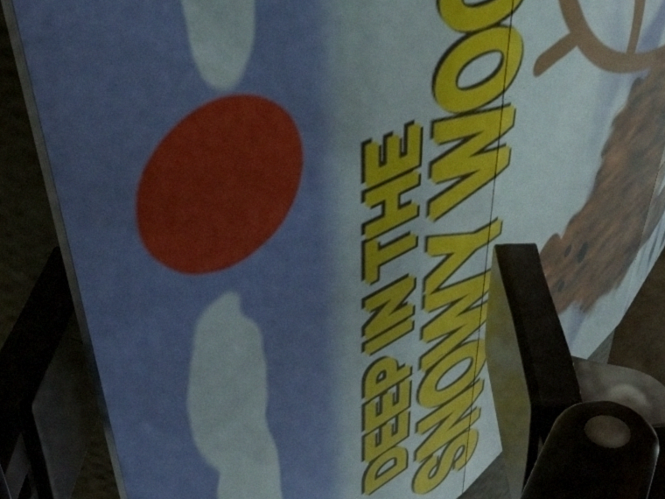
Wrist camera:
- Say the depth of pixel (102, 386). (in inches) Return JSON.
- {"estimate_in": 5.1}
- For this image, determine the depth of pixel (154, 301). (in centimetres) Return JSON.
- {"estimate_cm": 12.7}
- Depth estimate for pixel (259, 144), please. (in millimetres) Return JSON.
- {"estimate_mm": 126}
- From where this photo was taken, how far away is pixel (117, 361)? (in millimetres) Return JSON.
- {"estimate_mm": 128}
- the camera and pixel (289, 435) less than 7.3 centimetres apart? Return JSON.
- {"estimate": false}
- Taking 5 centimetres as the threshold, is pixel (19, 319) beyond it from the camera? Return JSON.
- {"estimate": true}
